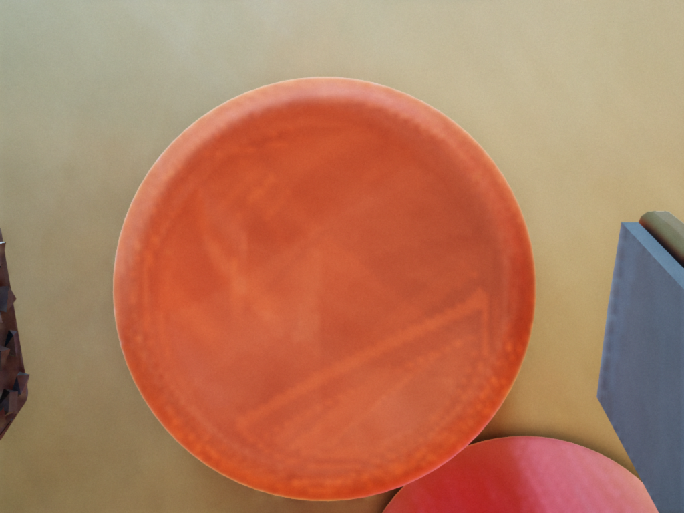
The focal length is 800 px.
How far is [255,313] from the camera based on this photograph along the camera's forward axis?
10.3 centimetres

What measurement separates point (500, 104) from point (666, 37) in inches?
1.61

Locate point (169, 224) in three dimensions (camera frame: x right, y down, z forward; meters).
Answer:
(-0.022, -0.004, 0.103)

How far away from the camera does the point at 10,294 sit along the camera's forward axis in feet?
0.316

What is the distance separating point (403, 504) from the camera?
171mm

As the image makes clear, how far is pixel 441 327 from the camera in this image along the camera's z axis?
0.102 meters

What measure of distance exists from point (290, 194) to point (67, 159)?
10.1 centimetres

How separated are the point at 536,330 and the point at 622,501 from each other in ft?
0.147

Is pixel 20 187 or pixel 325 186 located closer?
pixel 325 186

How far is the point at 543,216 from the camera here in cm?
18.3

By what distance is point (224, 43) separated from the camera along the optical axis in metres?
0.186

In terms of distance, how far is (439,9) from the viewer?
186 millimetres

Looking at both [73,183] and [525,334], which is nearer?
[525,334]

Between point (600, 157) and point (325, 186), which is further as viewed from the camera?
point (600, 157)

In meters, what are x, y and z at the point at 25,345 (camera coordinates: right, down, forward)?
(-0.072, 0.020, 0.184)

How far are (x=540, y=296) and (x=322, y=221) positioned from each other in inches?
3.66

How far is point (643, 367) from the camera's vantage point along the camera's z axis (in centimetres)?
8.8

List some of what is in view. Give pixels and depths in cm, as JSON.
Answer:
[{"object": "orange red plastic cup", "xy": [323, 342], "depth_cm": 10.2}]
